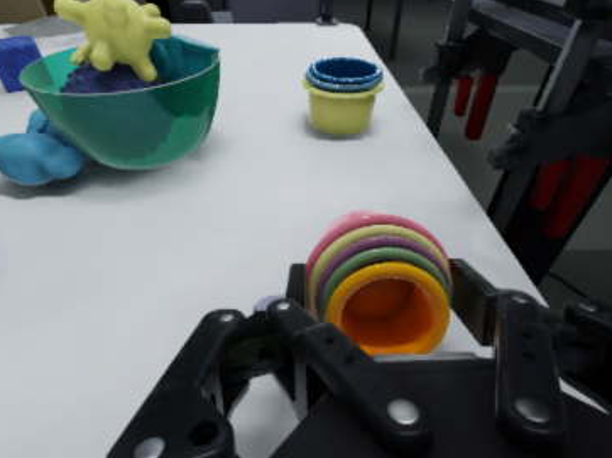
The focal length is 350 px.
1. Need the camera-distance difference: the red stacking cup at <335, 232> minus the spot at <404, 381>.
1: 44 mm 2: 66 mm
2: 66 mm
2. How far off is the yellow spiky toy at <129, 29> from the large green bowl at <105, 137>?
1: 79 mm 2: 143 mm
1: 79 mm
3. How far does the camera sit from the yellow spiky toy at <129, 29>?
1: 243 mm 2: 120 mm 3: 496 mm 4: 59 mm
1: 243 mm
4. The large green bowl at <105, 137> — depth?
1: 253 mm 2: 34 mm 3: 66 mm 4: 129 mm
1: 253 mm
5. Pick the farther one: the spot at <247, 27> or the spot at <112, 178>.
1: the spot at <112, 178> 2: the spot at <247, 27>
2: the spot at <247, 27>
